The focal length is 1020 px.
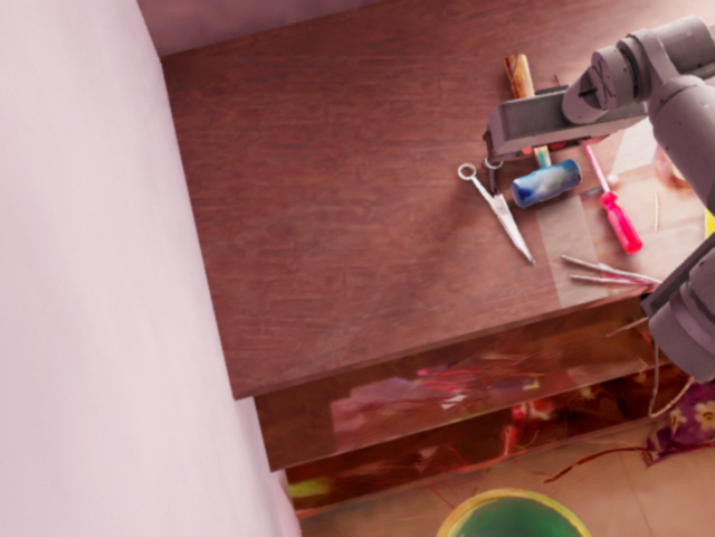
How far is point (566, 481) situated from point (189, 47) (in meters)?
1.096

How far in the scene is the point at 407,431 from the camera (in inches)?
64.91

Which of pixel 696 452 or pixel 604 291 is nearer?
pixel 604 291

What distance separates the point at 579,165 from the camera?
1.458 m

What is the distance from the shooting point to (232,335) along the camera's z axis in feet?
4.522

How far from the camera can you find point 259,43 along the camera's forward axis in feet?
5.224

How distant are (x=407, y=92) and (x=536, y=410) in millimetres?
774

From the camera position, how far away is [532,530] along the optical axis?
1.446 m

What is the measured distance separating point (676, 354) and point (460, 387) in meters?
0.828

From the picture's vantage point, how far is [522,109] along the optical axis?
46.39 inches

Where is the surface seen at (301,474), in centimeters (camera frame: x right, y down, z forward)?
(-11.0, 40.2, 198.2)

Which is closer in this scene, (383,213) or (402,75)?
(383,213)

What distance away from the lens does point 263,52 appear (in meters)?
1.584

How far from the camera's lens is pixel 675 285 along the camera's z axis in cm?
90.9

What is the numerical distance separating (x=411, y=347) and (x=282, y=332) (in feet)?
0.579

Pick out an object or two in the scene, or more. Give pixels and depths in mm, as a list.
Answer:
- red screwdriver (635, 242): 1361 mm
- hammer (566, 171): 1406 mm
- silver scissors (508, 222): 1418 mm

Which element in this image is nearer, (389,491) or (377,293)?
(377,293)

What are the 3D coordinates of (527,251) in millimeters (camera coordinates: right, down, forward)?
(235, -24, 1400)
